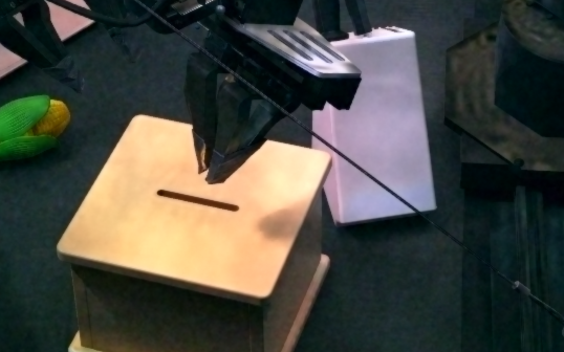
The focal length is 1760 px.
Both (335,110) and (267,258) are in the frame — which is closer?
(267,258)

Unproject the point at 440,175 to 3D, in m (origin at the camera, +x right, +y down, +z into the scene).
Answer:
(0.126, 0.000, 1.390)

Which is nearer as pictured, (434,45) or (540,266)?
(540,266)

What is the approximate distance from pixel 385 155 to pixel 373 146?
0.038 ft

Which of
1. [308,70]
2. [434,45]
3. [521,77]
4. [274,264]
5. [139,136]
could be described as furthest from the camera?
[434,45]

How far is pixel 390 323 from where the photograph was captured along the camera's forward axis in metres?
1.272

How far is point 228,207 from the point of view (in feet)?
3.963

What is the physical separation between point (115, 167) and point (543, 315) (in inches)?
12.64

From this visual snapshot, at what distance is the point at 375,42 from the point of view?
4.266 feet

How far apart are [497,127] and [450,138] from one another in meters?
0.065

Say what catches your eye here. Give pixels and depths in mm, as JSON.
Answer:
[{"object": "black handled utensil", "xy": [352, 3], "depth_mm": 1304}, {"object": "wooden box", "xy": [166, 247], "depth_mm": 1173}, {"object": "toy corn cob", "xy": [12, 116], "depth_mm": 1380}, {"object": "green husk leaf", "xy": [21, 144], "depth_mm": 1381}]

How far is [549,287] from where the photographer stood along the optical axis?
1.299 meters

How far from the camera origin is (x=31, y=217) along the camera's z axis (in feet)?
4.460

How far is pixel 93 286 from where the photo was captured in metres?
1.197

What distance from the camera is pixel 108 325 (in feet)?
4.000

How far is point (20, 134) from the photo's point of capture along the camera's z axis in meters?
1.379

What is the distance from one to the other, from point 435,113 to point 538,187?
5.23 inches

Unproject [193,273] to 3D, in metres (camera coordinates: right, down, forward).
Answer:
(-0.058, 0.064, 1.155)
